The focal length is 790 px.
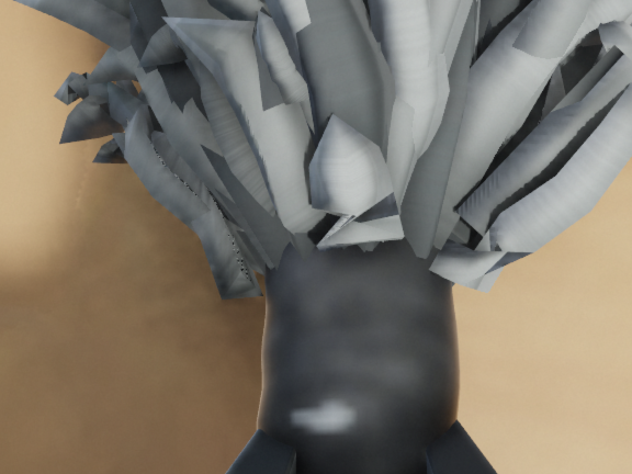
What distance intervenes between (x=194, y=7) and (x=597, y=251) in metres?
0.137

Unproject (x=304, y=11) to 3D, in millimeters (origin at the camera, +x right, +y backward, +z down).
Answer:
(-1, -81, -23)

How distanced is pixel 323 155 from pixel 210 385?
0.119 metres

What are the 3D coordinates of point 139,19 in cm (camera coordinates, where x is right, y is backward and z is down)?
(-2.3, -10.1, -2.8)

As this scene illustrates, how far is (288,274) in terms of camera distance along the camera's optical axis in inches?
3.73

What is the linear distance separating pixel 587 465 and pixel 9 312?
144 millimetres

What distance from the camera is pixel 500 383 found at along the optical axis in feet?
0.613

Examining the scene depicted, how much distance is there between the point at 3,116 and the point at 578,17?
0.173 meters

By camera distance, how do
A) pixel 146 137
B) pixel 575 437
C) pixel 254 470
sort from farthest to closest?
pixel 575 437 > pixel 146 137 > pixel 254 470

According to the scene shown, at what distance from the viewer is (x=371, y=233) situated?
0.284ft

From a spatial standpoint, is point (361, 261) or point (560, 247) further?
point (560, 247)

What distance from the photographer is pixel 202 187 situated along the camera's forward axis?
10.5 cm

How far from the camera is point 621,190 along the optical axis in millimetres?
201

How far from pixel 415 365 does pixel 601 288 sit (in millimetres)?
120

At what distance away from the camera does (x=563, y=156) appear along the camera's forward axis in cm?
9.2

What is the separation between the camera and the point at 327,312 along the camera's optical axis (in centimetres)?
9.1

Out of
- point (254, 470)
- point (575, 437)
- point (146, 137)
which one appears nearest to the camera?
point (254, 470)

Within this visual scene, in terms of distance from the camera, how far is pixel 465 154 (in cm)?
9.3

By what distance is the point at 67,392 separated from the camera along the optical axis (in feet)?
0.633

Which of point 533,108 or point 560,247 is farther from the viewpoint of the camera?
point 560,247

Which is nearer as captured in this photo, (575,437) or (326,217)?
(326,217)

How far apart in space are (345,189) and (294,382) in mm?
23

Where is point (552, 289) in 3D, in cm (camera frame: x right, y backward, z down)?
(5.8, -19.3, 1.3)
